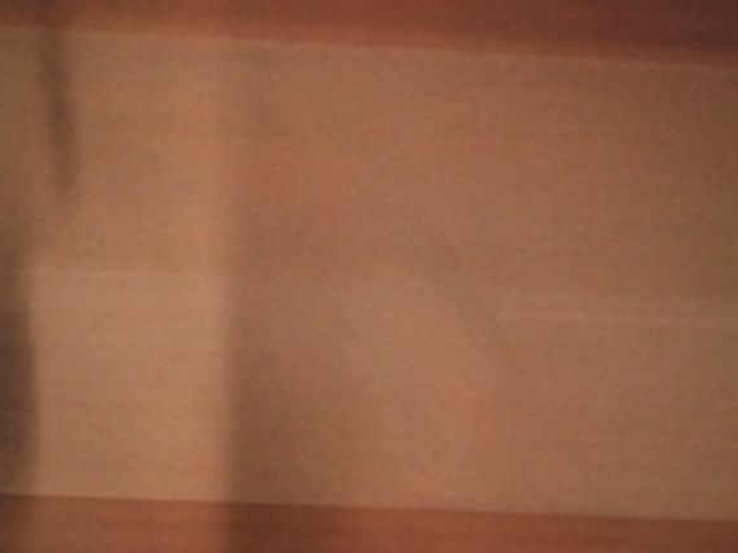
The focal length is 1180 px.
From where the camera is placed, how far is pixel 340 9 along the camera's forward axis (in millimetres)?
146

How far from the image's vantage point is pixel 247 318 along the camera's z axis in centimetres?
14.9

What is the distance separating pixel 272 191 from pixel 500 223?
0.095ft

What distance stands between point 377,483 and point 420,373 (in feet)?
0.050

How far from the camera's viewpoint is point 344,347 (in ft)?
0.489

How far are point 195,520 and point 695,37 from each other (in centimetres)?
8.8

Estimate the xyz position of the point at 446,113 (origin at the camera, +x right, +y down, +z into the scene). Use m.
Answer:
(0.010, -0.020, 0.147)

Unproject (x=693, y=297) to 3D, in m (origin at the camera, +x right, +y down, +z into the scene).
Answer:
(0.042, 0.003, 0.150)

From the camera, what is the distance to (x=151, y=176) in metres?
0.147

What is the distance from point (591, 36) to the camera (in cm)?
14.7

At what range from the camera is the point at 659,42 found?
14.7 cm

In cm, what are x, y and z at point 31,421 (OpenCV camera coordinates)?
(-4.2, 1.8, 14.9)

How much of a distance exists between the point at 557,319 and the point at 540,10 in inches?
1.53

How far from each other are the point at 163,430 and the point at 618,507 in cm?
5.9

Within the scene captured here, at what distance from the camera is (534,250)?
0.149 m

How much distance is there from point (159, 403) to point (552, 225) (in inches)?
2.15

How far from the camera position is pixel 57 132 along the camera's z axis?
0.481 feet

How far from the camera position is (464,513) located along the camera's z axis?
0.494 feet
